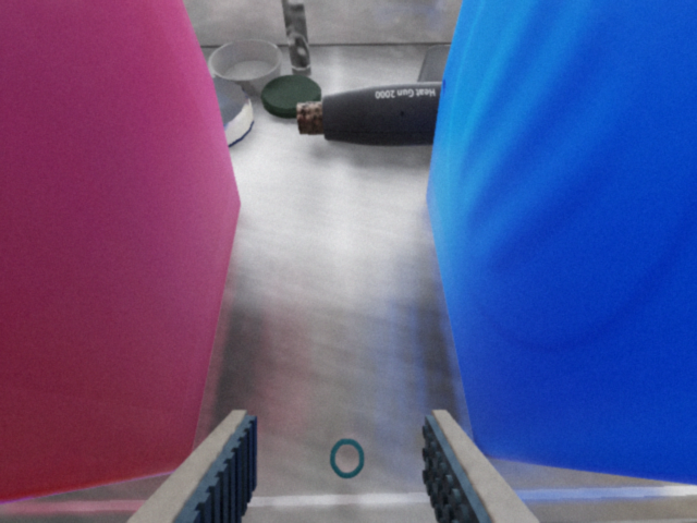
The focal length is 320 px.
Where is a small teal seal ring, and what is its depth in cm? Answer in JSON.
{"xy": [340, 441], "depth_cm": 22.1}
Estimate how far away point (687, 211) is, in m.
0.09
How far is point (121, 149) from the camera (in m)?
0.16
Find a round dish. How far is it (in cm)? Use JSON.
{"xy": [252, 55], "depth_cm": 48.6}
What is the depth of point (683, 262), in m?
0.09
